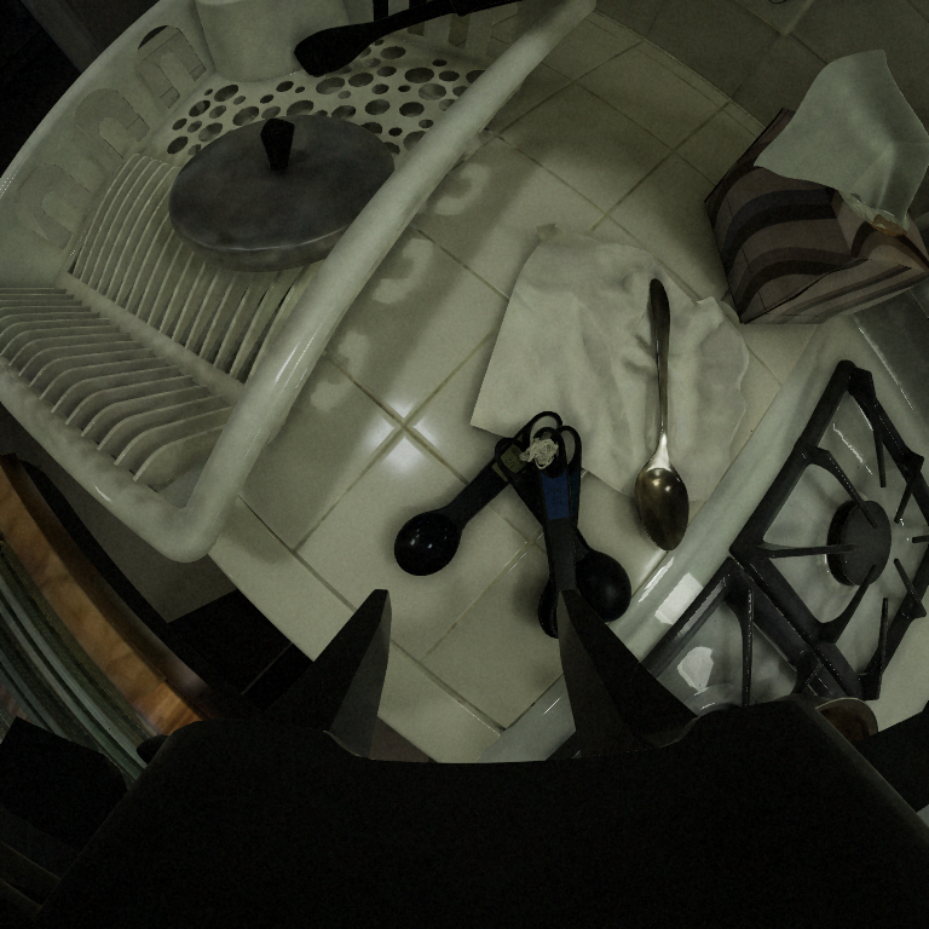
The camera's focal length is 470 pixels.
1. In the robot's wrist image, does the tool tip move up or down to aim at the white dish rack located at (121, 380)?
up
2. Distance the end effector must still advance to draw level with the white cloth located at (589, 310)? [cm]
21.9
3. Measure the sideways offset of the burner grate located at (796, 650) from the jaws. [cm] Count right as positive.
27.2
4. What planar nudge makes the fingers point straight at the silver pot lid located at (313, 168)? [cm] Count right and down as positive.
[-9.9, -14.1]
5. So if I just push forward from here, do I pass within 3 cm of the measuring spoons located at (558, 513)?
No
